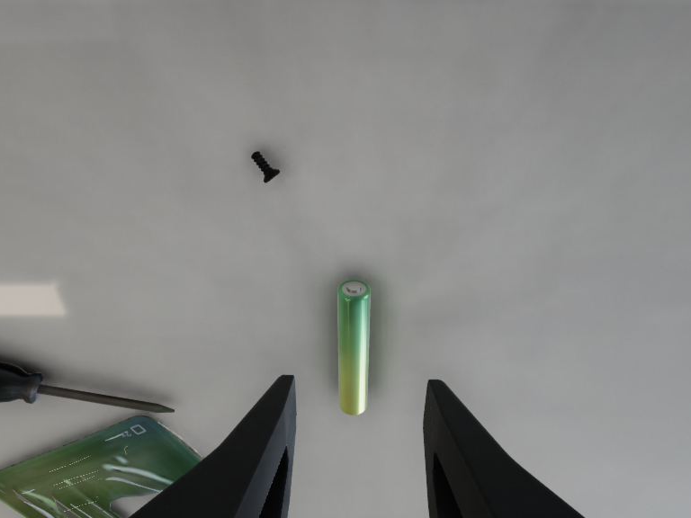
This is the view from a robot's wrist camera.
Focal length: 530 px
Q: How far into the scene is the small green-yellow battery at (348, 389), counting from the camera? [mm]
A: Looks like 138 mm.
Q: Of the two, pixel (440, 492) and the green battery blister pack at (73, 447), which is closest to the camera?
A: Pixel (440, 492) is closer.
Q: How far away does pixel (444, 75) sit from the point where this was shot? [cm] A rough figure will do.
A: The depth is 10 cm.
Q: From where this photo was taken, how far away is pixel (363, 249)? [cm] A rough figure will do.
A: 12 cm or so.
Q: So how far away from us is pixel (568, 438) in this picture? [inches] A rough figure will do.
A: Pixel (568, 438) sits about 6 in away.
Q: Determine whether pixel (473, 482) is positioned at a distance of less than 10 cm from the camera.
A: yes
